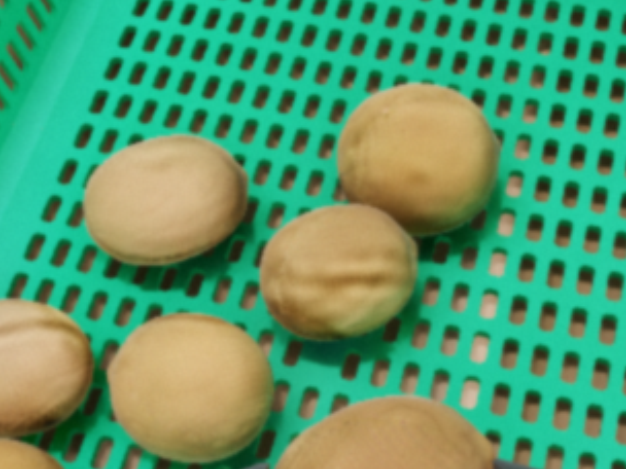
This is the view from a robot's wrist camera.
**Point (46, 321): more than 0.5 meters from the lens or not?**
No.

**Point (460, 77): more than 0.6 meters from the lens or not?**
No.

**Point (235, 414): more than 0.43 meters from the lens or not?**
No.

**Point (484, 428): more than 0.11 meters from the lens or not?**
Yes.

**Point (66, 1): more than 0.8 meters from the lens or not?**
No.

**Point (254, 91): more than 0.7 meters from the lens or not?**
No.

